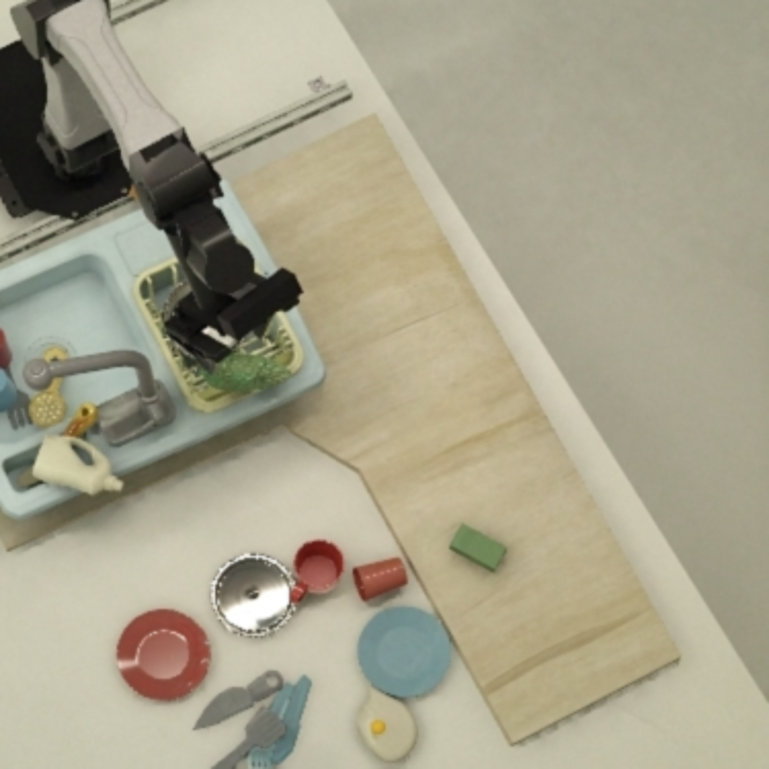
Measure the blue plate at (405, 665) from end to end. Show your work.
Physical span ≈ 10.5 cm
Edge pixels: (357, 652), (451, 652)
Span in pixels = 451 − 357 = 94 px
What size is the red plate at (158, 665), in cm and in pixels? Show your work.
Physical span ≈ 10.5 cm
Edge pixels: (116, 654), (210, 654)
Span in pixels = 210 − 116 = 94 px
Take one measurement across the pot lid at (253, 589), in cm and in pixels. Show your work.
Physical span ≈ 9.6 cm
Edge pixels: (253, 554), (253, 637)
Span in pixels = 637 − 554 = 83 px
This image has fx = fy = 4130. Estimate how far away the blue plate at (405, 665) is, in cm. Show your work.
Distance from the camera = focal length × physical span / span in pixels = 4130 × 10.5 / 94 = 461.3 cm
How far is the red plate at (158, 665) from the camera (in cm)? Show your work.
Distance from the camera = focal length × physical span / span in pixels = 4130 × 10.5 / 94 = 461.3 cm
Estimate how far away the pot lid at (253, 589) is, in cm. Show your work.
Distance from the camera = focal length × physical span / span in pixels = 4130 × 9.6 / 83 = 477.7 cm
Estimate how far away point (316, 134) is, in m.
4.829
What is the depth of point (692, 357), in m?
5.530
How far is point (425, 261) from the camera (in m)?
4.768
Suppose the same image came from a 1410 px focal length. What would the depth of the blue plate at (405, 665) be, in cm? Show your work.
Distance from the camera = focal length × physical span / span in pixels = 1410 × 10.5 / 94 = 157.5 cm
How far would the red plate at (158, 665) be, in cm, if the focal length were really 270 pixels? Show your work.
Distance from the camera = focal length × physical span / span in pixels = 270 × 10.5 / 94 = 30.2 cm
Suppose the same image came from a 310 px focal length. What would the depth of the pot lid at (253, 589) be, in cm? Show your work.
Distance from the camera = focal length × physical span / span in pixels = 310 × 9.6 / 83 = 35.9 cm
